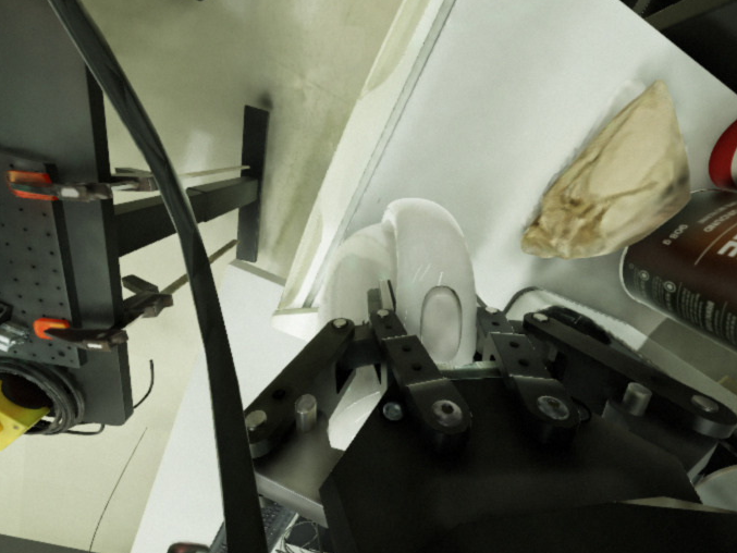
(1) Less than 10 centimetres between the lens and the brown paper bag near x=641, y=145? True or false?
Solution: false
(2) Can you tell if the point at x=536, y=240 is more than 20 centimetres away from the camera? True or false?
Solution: true
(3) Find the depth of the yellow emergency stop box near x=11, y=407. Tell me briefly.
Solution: Its depth is about 41.0 centimetres.
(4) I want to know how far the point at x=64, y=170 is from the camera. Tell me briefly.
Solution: Roughly 32.7 centimetres from the viewpoint.
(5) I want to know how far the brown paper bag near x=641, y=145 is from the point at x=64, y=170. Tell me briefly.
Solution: Best guess: 61.4 centimetres.
